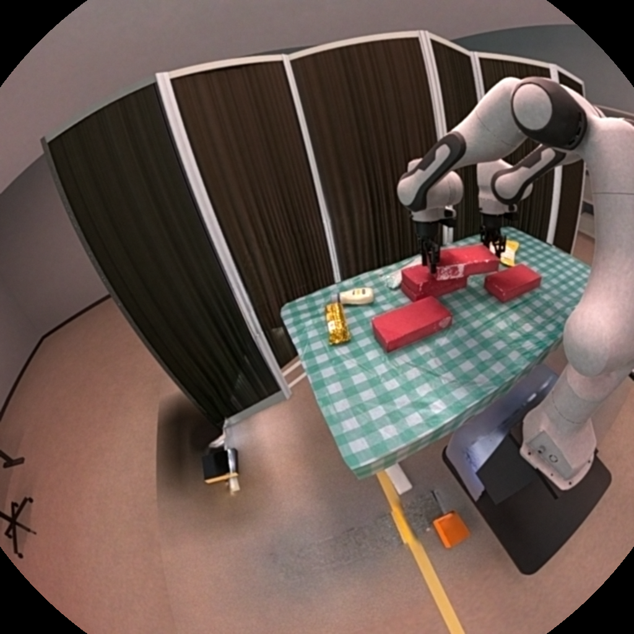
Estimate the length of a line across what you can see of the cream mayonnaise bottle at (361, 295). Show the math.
Physical size ≈ 12.0 cm
Edges: (340, 295), (373, 295)
Size in the image = 373 − 340 = 33 px
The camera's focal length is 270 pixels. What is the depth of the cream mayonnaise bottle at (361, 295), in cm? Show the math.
Depth = focal length × physical size / size in the image = 270 × 12.0 / 33 = 98.2 cm
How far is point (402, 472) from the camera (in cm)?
106.9
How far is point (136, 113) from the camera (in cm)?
59.3
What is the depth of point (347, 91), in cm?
86.0
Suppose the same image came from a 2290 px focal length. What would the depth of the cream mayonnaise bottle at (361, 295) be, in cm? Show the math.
Depth = focal length × physical size / size in the image = 2290 × 12.0 / 33 = 832.7 cm
